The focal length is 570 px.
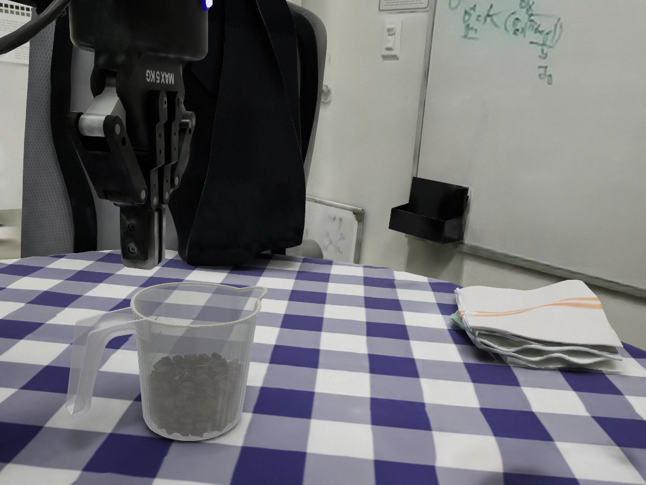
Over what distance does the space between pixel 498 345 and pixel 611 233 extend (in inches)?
41.95

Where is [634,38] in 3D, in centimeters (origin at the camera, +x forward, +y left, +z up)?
(133.9, -73.8, 48.1)

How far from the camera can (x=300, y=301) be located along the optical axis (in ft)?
2.12

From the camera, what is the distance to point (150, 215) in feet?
1.12

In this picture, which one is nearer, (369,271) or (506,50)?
(369,271)

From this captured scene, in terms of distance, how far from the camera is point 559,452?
389 millimetres

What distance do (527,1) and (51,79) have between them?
1.27 metres

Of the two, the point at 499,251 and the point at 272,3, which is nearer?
the point at 272,3

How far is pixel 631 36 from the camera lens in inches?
52.89

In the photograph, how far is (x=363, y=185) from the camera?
201.8cm

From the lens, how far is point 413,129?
1.84 metres

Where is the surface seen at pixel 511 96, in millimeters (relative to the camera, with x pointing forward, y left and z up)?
(1574, -523, 406)

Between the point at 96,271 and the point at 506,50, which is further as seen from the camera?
the point at 506,50

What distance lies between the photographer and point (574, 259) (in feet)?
4.92

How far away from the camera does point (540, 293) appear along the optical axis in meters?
0.64

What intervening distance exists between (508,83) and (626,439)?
133.6 cm

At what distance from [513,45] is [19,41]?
1.54 metres
